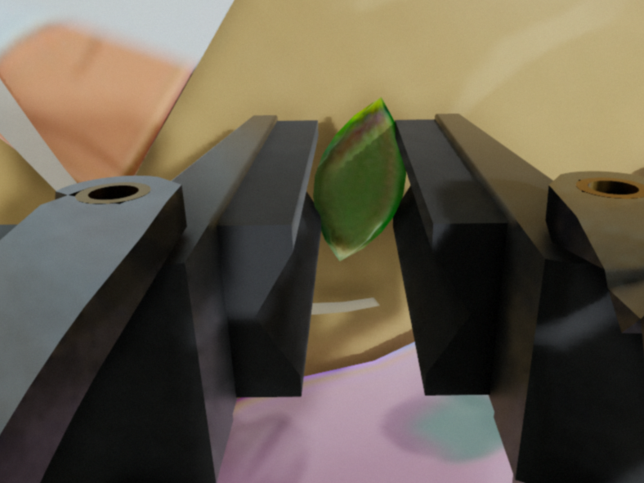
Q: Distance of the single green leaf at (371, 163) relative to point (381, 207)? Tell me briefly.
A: Around 0.9 cm.
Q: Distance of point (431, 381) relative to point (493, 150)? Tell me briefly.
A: Around 3.5 cm.
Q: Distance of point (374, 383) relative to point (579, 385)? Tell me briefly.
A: Around 10.8 cm.
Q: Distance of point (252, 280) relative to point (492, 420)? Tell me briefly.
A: Around 11.9 cm.
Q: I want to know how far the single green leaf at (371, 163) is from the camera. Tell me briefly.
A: Somewhere near 11.1 cm.
